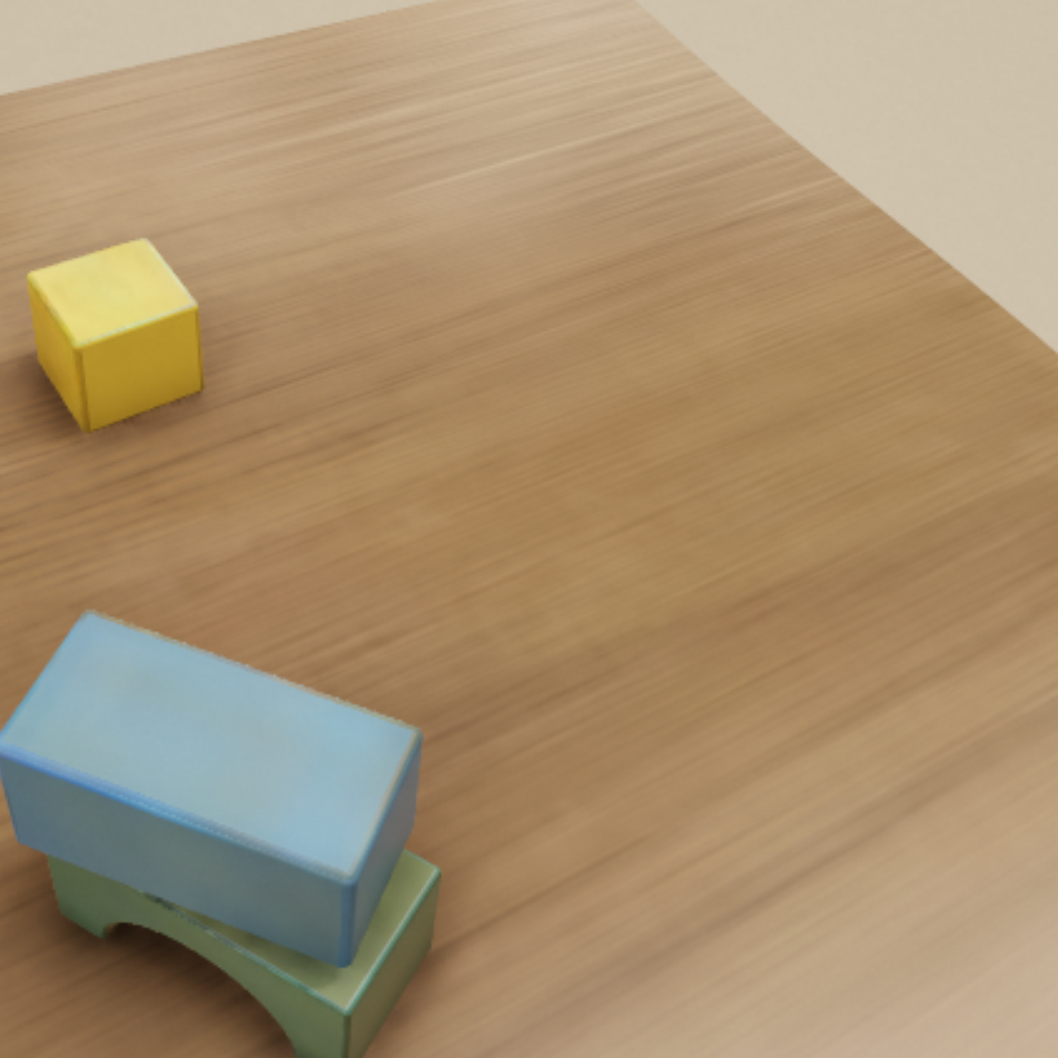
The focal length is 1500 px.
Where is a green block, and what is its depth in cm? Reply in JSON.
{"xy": [324, 1036], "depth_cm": 24.5}
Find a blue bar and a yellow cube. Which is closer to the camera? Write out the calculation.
Blue bar: pixel (312, 871), depth ≈ 21.9 cm
Yellow cube: pixel (144, 319), depth ≈ 33.9 cm
Compare the depths: 21.9 < 33.9
Closer to the camera: blue bar
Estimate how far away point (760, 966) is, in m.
0.279
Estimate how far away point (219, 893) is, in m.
0.235
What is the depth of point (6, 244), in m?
0.394
